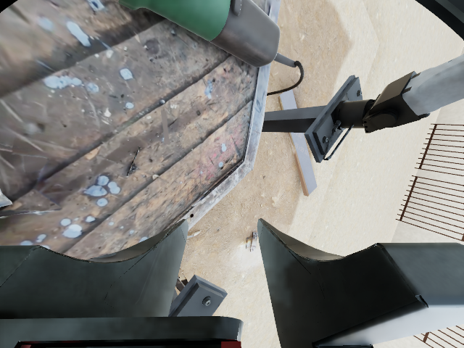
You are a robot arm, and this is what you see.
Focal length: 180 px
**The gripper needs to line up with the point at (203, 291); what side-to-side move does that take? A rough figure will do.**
That's 4cm left.

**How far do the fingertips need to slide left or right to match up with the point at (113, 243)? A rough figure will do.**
From here, 16cm left.

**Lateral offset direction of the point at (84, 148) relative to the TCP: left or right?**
Looks like left.

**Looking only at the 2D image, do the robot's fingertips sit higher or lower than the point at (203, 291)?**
The robot's fingertips are higher in the 2D image.

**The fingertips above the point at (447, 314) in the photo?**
Yes.

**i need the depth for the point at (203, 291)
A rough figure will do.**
Approximately 31cm.

